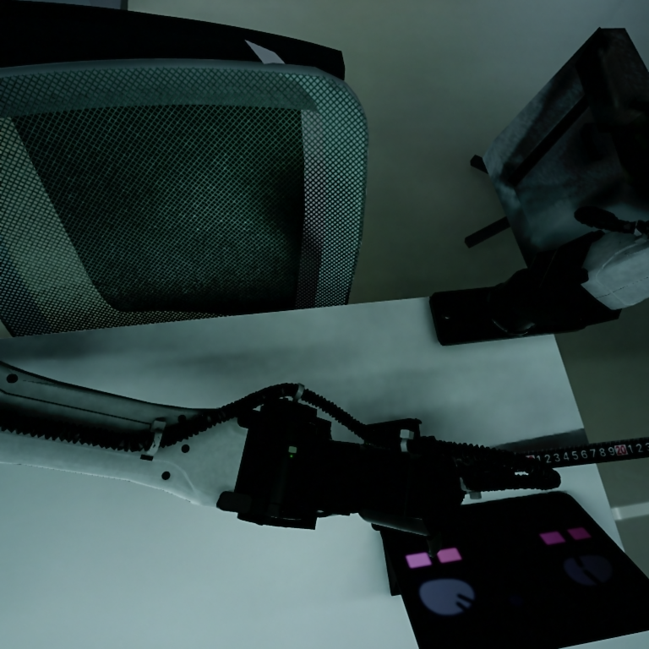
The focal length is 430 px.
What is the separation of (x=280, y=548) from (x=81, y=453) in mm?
294

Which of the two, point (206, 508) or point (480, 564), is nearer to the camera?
point (480, 564)

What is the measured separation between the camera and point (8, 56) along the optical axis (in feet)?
1.388

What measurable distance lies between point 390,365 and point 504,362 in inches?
5.93

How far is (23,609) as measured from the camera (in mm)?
424

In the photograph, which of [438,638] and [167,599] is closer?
[438,638]

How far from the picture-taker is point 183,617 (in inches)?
17.10

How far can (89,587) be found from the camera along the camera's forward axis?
1.429 ft

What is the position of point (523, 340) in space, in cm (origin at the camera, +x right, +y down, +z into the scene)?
(26.3, 2.2, 57.1)

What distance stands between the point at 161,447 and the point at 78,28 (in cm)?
40.9

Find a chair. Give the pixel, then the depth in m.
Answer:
[222, 117], 0.468 m

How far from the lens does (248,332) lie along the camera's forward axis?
54.1 centimetres

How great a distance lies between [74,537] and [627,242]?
1.991ft

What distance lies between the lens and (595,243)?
16.62 inches

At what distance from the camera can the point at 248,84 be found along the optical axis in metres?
0.400

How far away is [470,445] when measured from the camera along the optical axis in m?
0.270

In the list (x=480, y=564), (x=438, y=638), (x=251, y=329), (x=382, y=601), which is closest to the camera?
(x=438, y=638)

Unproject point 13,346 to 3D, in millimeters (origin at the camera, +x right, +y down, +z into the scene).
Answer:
(-366, 25, 509)
